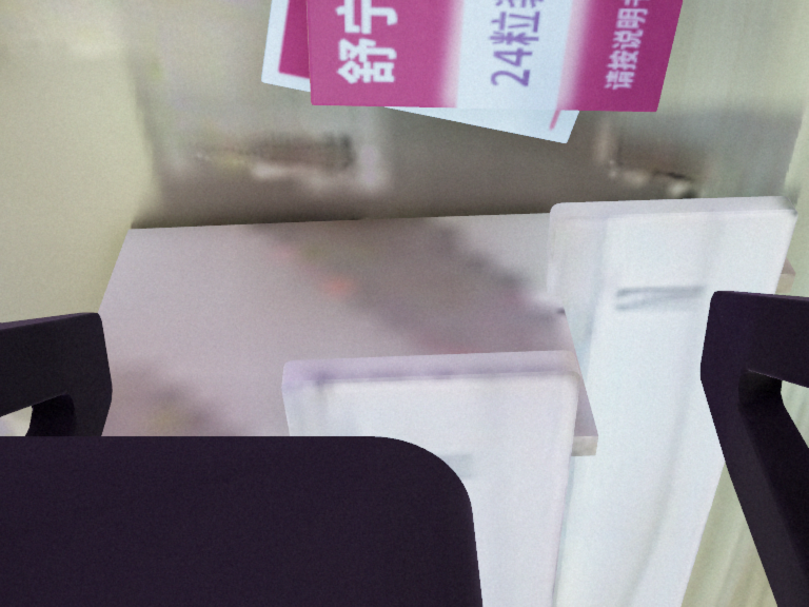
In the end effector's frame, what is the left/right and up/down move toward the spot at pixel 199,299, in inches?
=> The gripper should go 2.4in left and 1.8in down.
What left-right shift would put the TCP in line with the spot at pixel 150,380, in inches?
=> 2.7in left or so.
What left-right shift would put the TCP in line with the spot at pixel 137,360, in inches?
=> 2.9in left or so.
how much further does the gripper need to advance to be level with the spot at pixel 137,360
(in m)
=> Looks like 0.094m.
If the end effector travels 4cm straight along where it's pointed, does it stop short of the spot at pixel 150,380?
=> yes
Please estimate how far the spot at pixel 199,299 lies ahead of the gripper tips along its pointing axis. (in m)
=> Roughly 0.118m ahead of the tips.
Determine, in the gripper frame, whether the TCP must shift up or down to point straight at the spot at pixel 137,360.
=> The gripper should go down.
